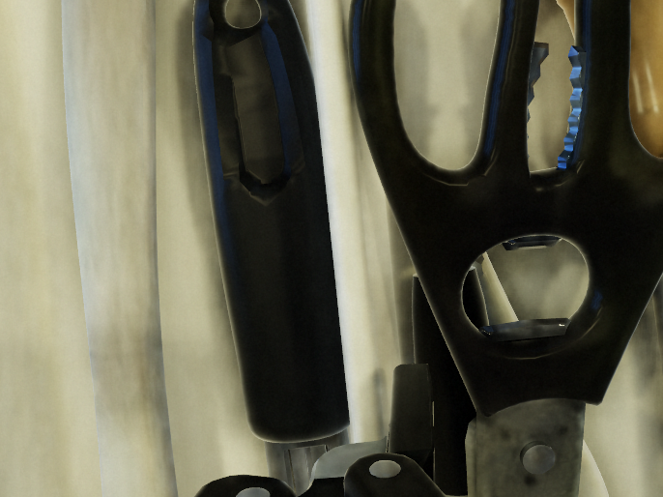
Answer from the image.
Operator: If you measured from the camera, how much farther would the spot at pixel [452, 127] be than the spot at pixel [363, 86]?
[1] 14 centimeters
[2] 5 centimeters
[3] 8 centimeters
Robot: 2
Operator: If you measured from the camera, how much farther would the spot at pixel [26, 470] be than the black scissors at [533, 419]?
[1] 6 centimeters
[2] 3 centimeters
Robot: 2
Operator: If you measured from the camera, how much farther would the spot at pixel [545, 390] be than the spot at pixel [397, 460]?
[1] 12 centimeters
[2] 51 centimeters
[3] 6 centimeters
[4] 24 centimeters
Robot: 3
